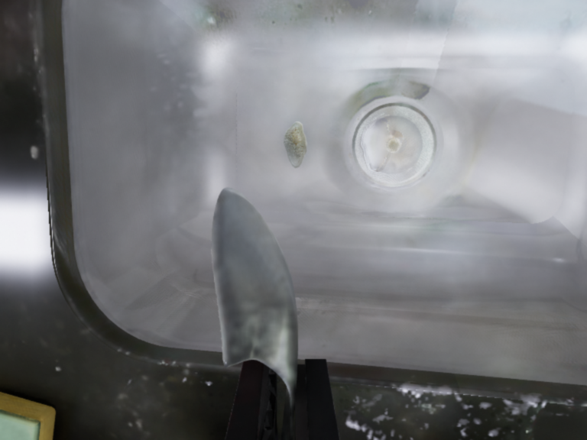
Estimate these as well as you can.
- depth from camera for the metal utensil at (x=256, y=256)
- ~4.8 inches
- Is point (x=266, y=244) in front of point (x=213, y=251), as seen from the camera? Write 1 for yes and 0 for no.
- 0
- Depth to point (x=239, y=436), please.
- ~4.5 inches
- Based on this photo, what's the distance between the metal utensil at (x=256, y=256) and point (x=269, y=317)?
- ~0.6 inches
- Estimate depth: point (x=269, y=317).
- ~4.6 inches
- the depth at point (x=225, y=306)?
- ~4.1 inches
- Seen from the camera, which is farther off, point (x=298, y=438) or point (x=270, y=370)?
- Point (x=270, y=370)
